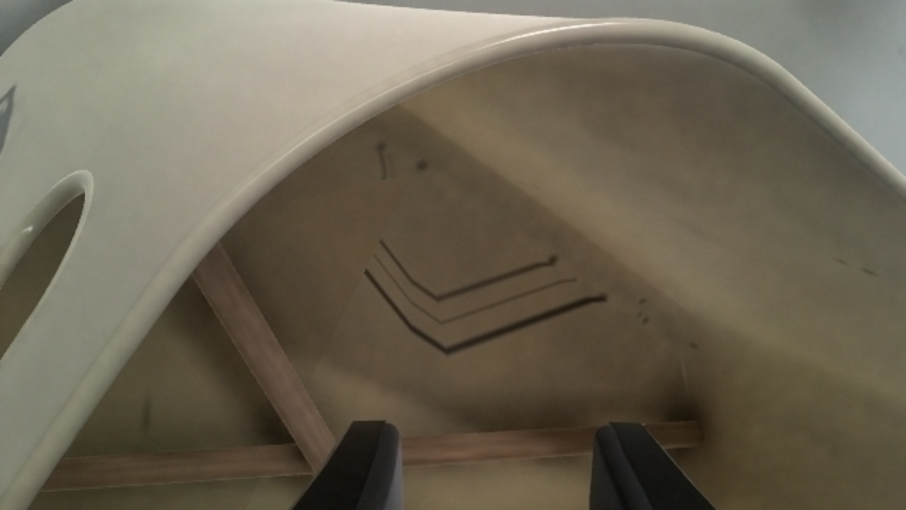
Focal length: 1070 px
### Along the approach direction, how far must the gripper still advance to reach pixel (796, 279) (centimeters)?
7.0 cm

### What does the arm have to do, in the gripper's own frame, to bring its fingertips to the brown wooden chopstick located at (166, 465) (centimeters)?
6.7 cm left / 5.5 cm down / 8.9 cm forward

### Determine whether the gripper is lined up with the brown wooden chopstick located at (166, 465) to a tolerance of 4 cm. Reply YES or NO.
NO

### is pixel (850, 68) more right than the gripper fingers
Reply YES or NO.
YES

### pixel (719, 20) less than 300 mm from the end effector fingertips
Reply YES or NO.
YES

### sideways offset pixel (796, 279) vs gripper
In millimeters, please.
58 mm right

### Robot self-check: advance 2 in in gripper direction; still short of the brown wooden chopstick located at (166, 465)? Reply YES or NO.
YES

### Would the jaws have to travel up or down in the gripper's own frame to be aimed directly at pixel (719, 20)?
up

